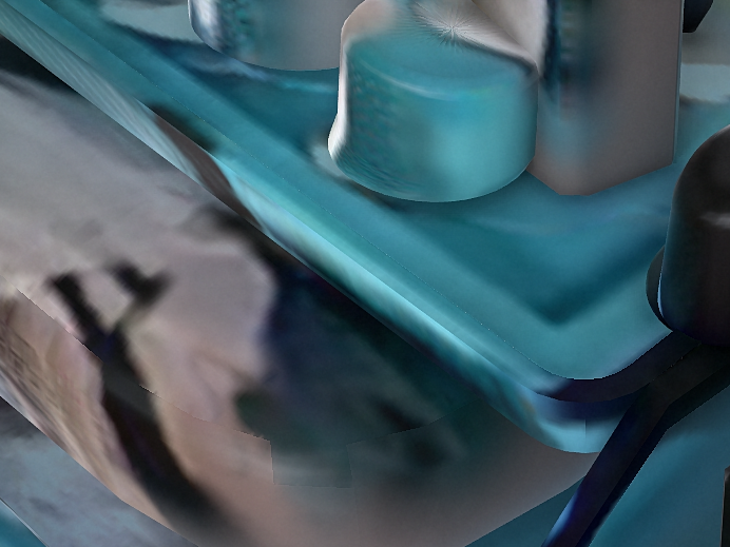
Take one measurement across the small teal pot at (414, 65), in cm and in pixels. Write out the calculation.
Physical size ≈ 5.7 cm
Edges: (338, 95), (536, 105)
Size in pixels = √((536 - 338)² + (105 - 95)²) = 198 px
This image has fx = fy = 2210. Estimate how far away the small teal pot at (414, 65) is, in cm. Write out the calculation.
Distance = focal length · physical size / size in pixels = 2210 · 5.7 / 198 = 63.6 cm
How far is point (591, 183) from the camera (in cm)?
63.5
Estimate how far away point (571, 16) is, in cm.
59.4
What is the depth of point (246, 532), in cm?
64.8
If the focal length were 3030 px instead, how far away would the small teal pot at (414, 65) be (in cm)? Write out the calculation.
Distance = focal length · physical size / size in pixels = 3030 · 5.7 / 198 = 87.2 cm
